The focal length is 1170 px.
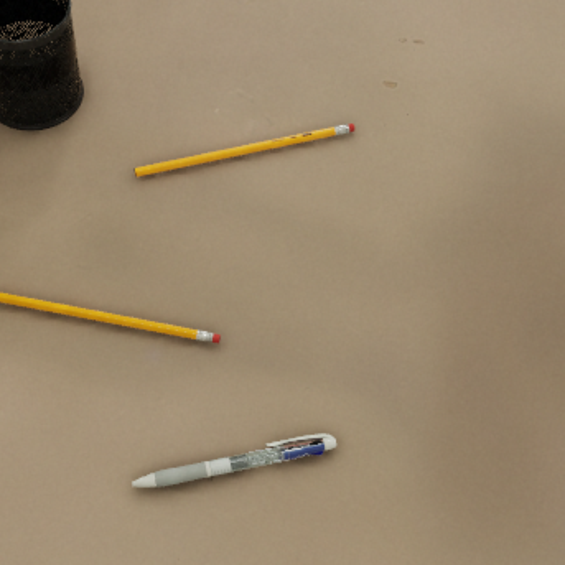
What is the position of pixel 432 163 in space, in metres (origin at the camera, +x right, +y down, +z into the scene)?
(0.123, -0.097, 0.970)

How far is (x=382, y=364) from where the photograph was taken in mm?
859

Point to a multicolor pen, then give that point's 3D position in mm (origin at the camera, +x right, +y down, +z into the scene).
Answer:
[320,443], at (26, 112, 809)

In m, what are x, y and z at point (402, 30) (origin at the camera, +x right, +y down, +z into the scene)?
(0.107, -0.224, 1.056)

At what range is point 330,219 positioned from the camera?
93.2 centimetres

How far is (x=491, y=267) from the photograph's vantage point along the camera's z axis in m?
0.913

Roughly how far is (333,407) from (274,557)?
12.2cm

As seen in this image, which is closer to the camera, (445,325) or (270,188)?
(445,325)

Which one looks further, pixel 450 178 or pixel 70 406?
pixel 450 178

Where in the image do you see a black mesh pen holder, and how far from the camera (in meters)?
(50,88), 0.939 meters

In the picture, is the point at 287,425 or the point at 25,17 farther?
the point at 25,17

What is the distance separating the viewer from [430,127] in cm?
99.2

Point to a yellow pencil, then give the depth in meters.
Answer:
(320, 132), 0.973 meters

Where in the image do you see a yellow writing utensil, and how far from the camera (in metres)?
[186, 335], 0.858 metres

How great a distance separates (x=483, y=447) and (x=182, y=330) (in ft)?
0.765

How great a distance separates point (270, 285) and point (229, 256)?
4.2cm

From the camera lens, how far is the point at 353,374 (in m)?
0.853

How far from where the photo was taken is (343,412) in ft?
2.738

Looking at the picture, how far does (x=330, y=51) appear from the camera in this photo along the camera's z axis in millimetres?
1036

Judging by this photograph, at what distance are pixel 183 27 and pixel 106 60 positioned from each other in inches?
3.05

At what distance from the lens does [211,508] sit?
78.8cm
